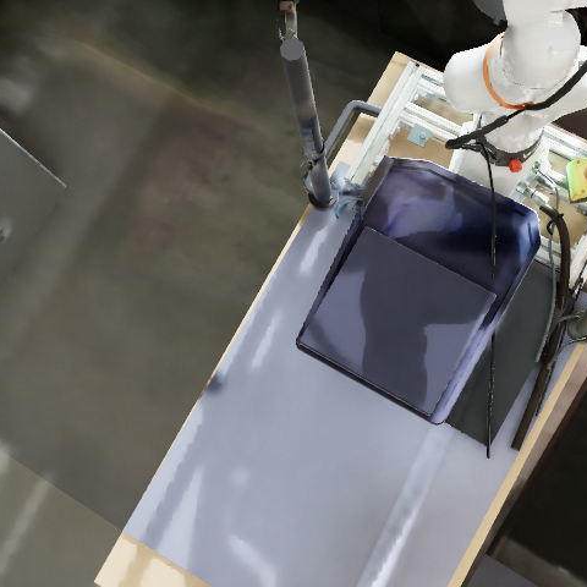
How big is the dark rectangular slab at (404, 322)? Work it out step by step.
Actual size ≈ 25.9 cm
Edge pixels: (332, 283), (463, 355)
Apparent size = √((463 - 332)² + (355 - 283)²) = 149 px
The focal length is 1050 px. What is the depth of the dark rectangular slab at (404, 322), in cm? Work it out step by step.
Depth = focal length × actual size / apparent size = 1050 × 25.9 / 149 = 182.5 cm
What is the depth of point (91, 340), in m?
2.896
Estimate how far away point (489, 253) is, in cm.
185.1
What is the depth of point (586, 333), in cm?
194.4
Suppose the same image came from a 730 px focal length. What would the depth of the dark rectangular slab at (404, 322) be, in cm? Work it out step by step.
Depth = focal length × actual size / apparent size = 730 × 25.9 / 149 = 126.9 cm
